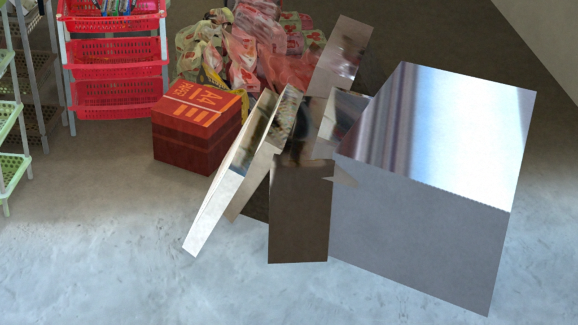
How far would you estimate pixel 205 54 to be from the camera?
4436 millimetres

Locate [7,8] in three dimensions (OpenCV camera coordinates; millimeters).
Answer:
(-1235, -678, 3899)

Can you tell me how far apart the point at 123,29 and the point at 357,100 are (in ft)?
3.751

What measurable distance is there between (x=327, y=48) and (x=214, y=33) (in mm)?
792

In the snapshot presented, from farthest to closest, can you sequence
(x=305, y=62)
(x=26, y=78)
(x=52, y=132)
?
(x=305, y=62), (x=52, y=132), (x=26, y=78)

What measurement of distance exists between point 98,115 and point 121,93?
0.832 ft

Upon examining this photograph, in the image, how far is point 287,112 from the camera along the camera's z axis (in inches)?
141.11

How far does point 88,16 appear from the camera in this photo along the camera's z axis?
13.647 feet

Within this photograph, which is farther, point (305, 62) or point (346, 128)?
point (305, 62)

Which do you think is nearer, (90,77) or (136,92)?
(90,77)

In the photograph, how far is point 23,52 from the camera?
13.702 ft

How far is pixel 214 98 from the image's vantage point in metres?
4.120

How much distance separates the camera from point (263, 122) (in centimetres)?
366.1

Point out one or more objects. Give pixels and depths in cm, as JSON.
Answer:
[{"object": "cream biscuit pack", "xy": [191, 55], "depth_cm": 441.3}, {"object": "pink biscuit packs", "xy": [265, 37], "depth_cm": 450.1}, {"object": "red basket rack", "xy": [91, 67], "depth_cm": 409.3}, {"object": "carton", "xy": [267, 102], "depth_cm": 377.9}]

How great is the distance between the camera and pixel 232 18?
4.545 metres

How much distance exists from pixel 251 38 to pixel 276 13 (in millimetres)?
180

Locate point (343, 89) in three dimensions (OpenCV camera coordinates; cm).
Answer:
(22.8, -30.6, 372.3)

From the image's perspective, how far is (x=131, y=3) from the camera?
4.060 metres
